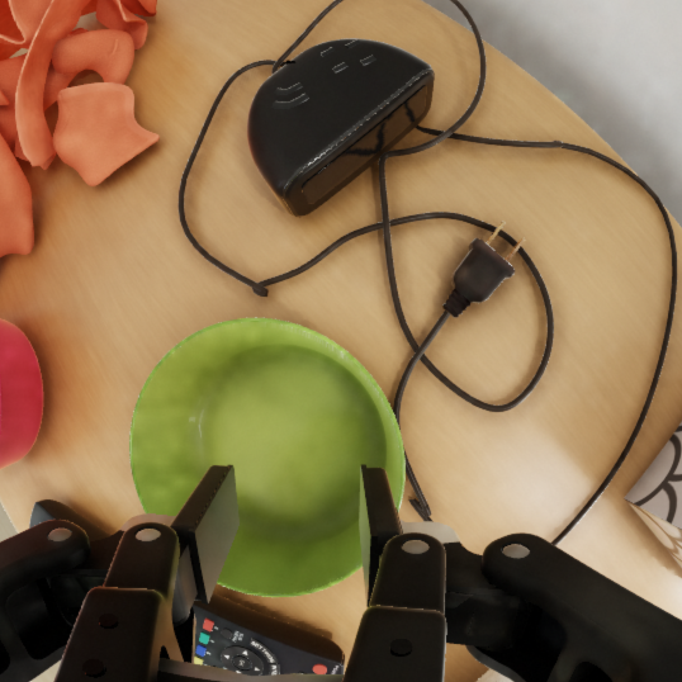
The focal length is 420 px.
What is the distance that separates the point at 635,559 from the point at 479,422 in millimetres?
134

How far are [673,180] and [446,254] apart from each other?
19.3 cm

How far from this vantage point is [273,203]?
0.21m

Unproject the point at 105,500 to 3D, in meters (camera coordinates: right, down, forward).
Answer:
(-0.144, 0.099, 0.216)

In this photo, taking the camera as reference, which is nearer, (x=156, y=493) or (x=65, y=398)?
(x=156, y=493)

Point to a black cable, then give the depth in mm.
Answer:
(489, 264), 181 mm

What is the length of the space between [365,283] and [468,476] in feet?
0.35

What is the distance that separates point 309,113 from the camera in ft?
0.55

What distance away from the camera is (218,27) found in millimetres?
232

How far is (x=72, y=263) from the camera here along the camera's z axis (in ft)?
0.76

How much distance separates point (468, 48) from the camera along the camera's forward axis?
20.6 cm

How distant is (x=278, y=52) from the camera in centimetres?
22.3

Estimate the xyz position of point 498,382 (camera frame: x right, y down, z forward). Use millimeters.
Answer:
(77, 20, 192)

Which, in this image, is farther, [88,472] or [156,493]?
[88,472]

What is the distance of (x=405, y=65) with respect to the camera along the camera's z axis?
16.3 centimetres

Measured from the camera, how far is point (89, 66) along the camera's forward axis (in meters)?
0.23

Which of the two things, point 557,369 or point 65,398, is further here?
point 65,398
